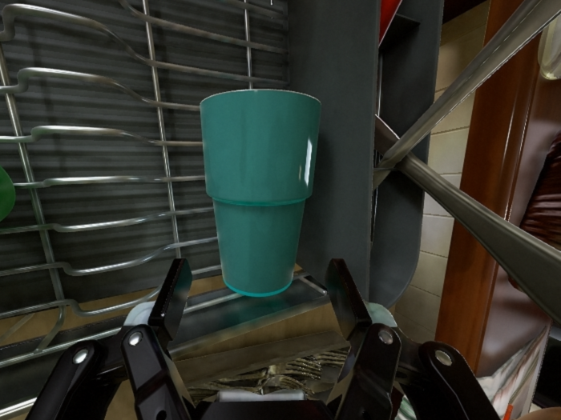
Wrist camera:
The side of the gripper that the metal utensil at (534, 15) is on is the right.
In the left-right direction, the teal cup at (253, 139) is displaced from the claw by 3 mm left.
From the fingertips, the distance to pixel (25, 229) comes to 165 mm.
